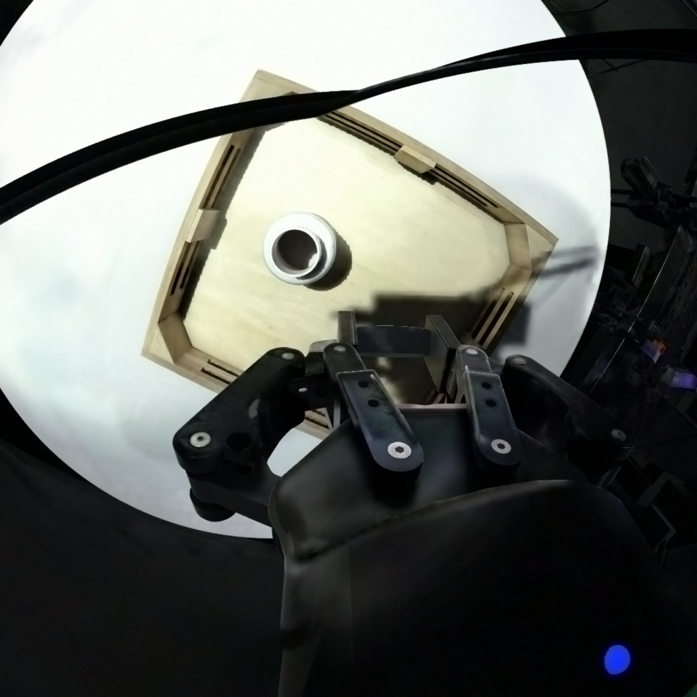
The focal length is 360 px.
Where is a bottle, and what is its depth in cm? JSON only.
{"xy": [311, 240], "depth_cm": 32.0}
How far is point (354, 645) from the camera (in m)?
0.032
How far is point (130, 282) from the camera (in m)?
0.332
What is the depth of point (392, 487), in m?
0.075
